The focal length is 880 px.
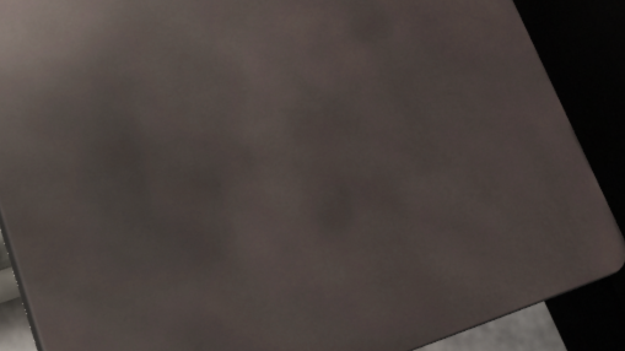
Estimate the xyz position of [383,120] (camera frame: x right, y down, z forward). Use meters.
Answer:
(0.076, -0.058, 0.941)

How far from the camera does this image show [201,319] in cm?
86.5

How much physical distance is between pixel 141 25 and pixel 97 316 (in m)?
0.309

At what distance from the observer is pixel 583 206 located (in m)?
0.940

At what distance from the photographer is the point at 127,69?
925 mm

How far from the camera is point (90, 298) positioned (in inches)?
33.81

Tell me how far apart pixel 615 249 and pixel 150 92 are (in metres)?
0.514

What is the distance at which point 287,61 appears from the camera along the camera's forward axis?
94.7 cm

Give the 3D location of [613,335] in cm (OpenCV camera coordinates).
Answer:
(57.0, 30.4, 168.4)

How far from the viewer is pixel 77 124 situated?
2.963ft

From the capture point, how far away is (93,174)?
2.924 feet

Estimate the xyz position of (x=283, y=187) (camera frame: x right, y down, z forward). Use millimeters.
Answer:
(-30, 12, 909)

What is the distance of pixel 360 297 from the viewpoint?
88.8cm

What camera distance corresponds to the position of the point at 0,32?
920 millimetres

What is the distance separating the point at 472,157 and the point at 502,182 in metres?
0.041

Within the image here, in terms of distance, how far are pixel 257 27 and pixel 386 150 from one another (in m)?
0.192

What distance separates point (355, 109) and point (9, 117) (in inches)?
14.05
